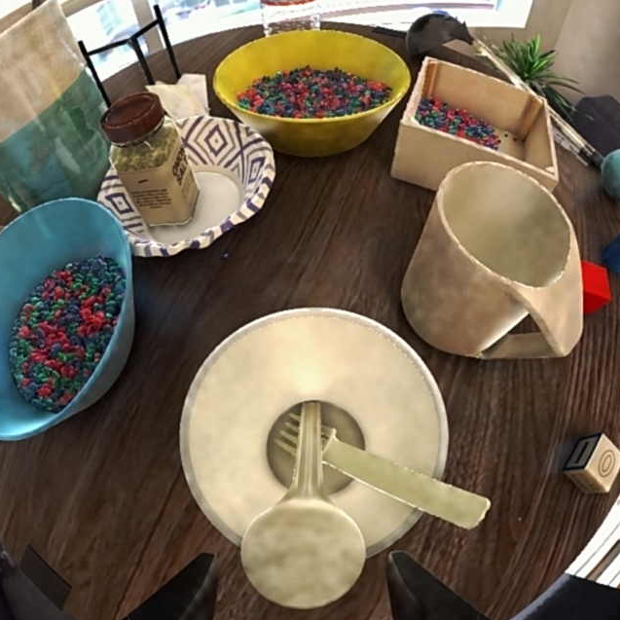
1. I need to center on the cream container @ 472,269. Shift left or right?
right
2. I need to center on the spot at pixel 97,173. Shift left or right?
left
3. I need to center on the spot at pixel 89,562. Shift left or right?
left
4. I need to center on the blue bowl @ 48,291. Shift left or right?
left
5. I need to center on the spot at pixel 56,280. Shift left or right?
left
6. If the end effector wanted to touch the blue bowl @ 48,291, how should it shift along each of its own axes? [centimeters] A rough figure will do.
21 left; 7 up; 18 forward
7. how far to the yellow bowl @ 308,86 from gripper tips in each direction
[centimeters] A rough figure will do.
1 right; 28 up; 27 forward
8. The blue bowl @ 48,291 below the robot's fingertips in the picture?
no
